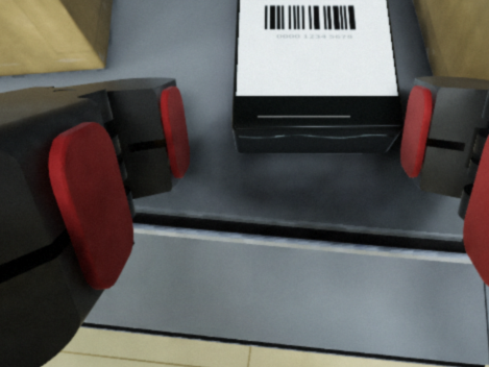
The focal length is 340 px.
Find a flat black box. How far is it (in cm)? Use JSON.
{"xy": [310, 58], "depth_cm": 16.2}
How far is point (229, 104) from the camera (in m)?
0.187
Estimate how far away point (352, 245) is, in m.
0.161
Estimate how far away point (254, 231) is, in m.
0.172
